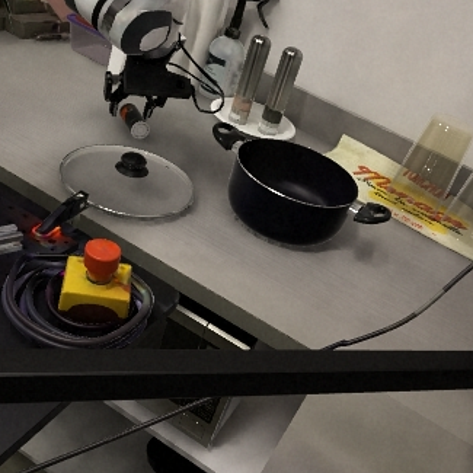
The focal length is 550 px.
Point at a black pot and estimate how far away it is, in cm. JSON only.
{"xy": [303, 178], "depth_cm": 116.8}
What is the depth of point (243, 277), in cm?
89.8
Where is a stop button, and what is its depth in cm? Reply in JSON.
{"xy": [102, 271], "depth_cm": 62.0}
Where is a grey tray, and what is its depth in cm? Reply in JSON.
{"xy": [19, 28], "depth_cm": 140.1}
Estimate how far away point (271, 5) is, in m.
1.415
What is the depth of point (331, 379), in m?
0.383
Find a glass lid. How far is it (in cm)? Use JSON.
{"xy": [141, 192], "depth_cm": 95.8}
